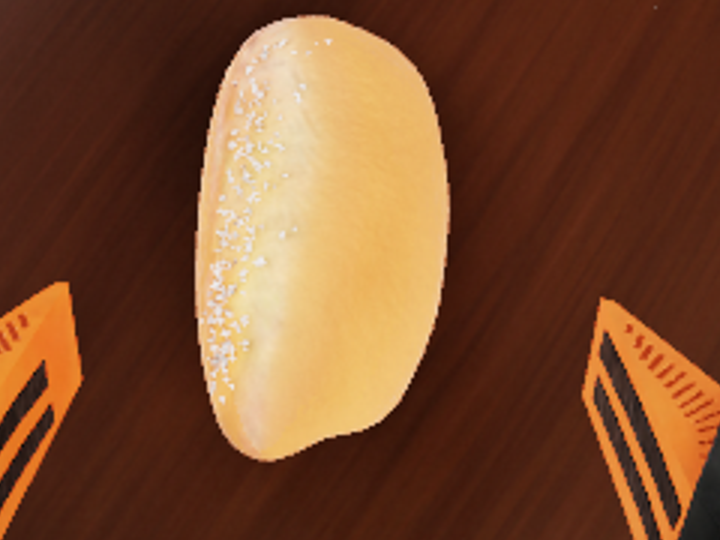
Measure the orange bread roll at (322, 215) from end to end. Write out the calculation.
Physical size ≈ 12.9 cm
Edges: (311, 443), (333, 18)
Apparent size = √((333 - 311)² + (443 - 18)²) = 426 px
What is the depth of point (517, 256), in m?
0.304
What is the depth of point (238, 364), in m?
0.237
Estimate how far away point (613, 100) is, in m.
0.312
